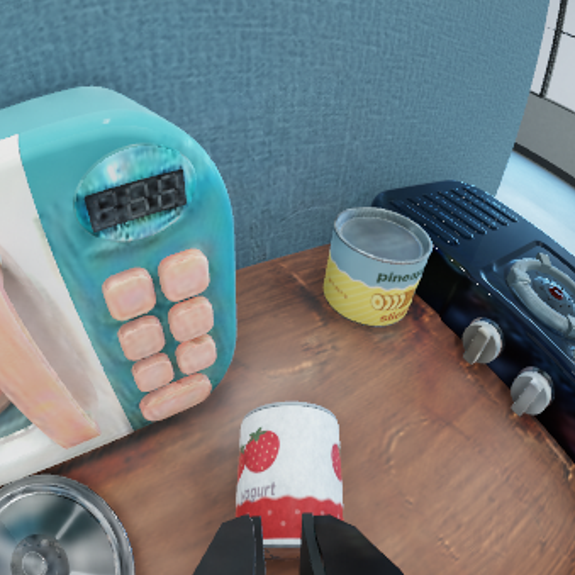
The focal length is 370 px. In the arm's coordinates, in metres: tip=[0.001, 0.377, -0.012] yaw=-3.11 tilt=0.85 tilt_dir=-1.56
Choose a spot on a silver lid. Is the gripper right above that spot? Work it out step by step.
Silver lid: at (55, 528)
Spot straight below the gripper: (268, 566)
Offset right in the image ≈ -0.104 m
Offset up in the image ≈ 0.007 m
Image right, in the arm's axes = (cos(yaw), sin(yaw)) = (cos(-3.11), sin(-3.11)) = (-1.000, -0.032)
Image up, in the arm's axes = (-sin(yaw), cos(yaw)) = (0.032, -1.000)
Move = offset right · image right + offset up · image up = -0.104 · (-1.000, -0.032) + 0.007 · (0.032, -1.000) = (0.104, -0.004) m
New position = tip + move = (0.001, 0.377) + (0.104, -0.004) = (0.105, 0.373) m
Distance to move = √(0.104² + (-0.004)²) = 0.104 m
Lined up (within 0.02 m)? 0.104 ≥ 0.02, so no
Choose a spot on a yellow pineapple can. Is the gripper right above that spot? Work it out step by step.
Yellow pineapple can: at (358, 273)
Spot straight below the gripper: (268, 566)
Offset right in the image ≈ 0.056 m
Offset up in the image ≈ 0.152 m
Image right, in the arm's axes = (cos(yaw), sin(yaw)) = (cos(-3.11), sin(-3.11)) = (-1.000, -0.032)
Image up, in the arm's axes = (-sin(yaw), cos(yaw)) = (0.032, -1.000)
Move = offset right · image right + offset up · image up = 0.056 · (-1.000, -0.032) + 0.152 · (0.032, -1.000) = (-0.051, -0.154) m
New position = tip + move = (0.001, 0.377) + (-0.051, -0.154) = (-0.050, 0.223) m
Distance to move = √((-0.051)² + (-0.154)²) = 0.162 m
Lined up (within 0.02 m)? 0.162 ≥ 0.02, so no
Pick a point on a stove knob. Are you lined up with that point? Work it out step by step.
Stove knob: at (485, 341)
Spot straight below the gripper: (268, 566)
Offset right in the image ≈ 0.137 m
Offset up in the image ≈ 0.111 m
Image right, in the arm's axes = (cos(yaw), sin(yaw)) = (cos(-3.11), sin(-3.11)) = (-1.000, -0.032)
Image up, in the arm's axes = (-sin(yaw), cos(yaw)) = (0.032, -1.000)
Move = offset right · image right + offset up · image up = 0.137 · (-1.000, -0.032) + 0.111 · (0.032, -1.000) = (-0.133, -0.115) m
New position = tip + move = (0.001, 0.377) + (-0.133, -0.115) = (-0.132, 0.262) m
Distance to move = √((-0.133)² + (-0.115)²) = 0.176 m
Lined up (within 0.02 m)? 0.176 ≥ 0.02, so no
